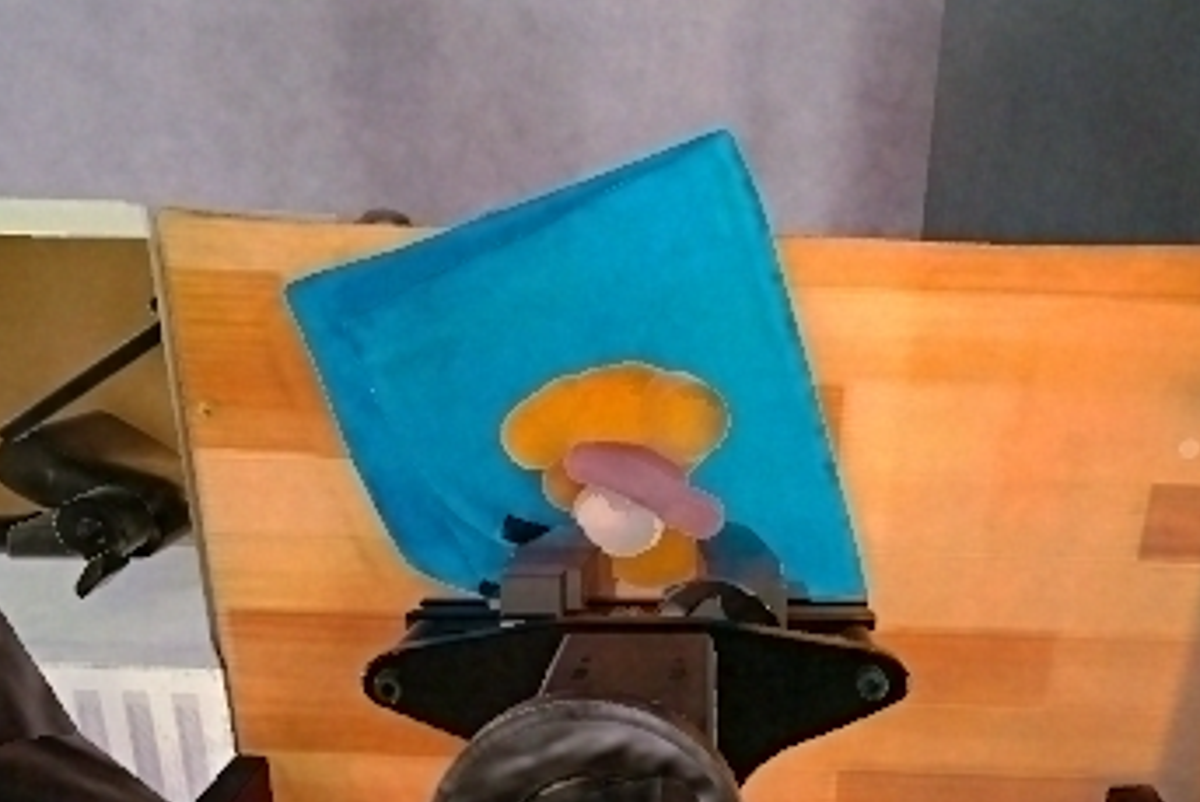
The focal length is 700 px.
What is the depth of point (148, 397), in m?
0.330
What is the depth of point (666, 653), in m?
0.120
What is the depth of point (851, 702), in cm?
13.0
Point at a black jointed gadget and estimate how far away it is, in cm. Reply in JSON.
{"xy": [106, 502], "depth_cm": 28.6}
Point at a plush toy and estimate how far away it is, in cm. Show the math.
Location: (610, 436)
Edge pixels: (576, 374), (703, 538)
Apparent size = sqrt((703 - 576)^2 + (538 - 374)^2) = 207 px
True size: about 5.0 cm
Distance = focal length * true size / apparent size = 700 * 5.0 / 207 = 16.9 cm
